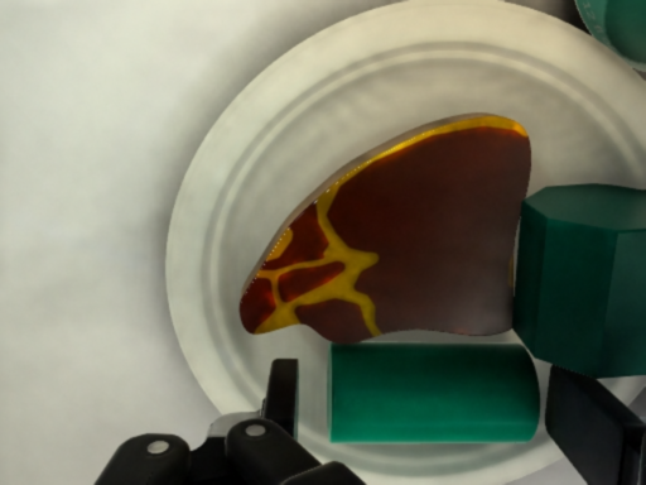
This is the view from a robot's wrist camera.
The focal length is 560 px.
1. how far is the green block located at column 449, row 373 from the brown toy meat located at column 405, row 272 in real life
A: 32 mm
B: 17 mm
A
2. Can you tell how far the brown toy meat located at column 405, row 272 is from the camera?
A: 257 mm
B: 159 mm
B
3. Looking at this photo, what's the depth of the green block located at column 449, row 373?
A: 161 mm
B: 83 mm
A
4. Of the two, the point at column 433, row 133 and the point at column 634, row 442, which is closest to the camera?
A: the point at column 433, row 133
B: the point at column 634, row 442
B
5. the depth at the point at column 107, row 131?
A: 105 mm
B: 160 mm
B
